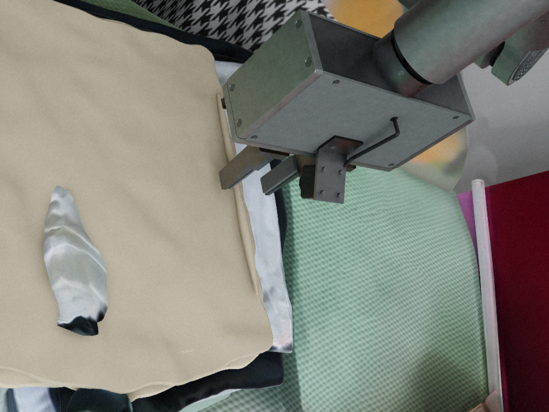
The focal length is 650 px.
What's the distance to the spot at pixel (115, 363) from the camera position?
40.4 centimeters from the camera.

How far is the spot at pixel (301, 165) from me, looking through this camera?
It's roughly 50.4 centimeters from the lens.

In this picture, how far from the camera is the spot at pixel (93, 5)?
Around 56.9 centimeters.

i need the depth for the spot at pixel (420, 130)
I'd say 44.6 centimeters.

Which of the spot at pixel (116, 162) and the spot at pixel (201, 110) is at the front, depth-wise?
The spot at pixel (116, 162) is the nearer one.

